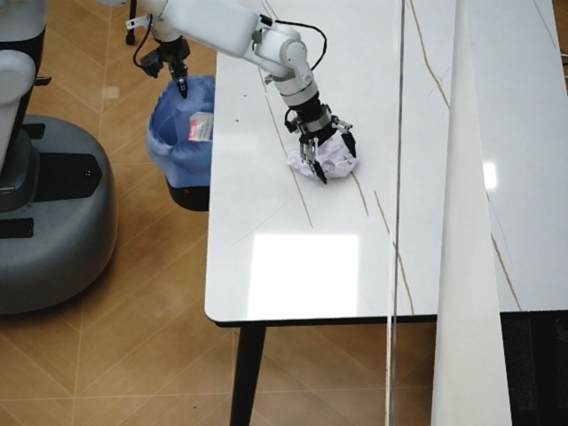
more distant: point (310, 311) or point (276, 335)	point (276, 335)
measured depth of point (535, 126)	3.32 m
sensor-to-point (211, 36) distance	3.02 m
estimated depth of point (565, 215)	3.15 m
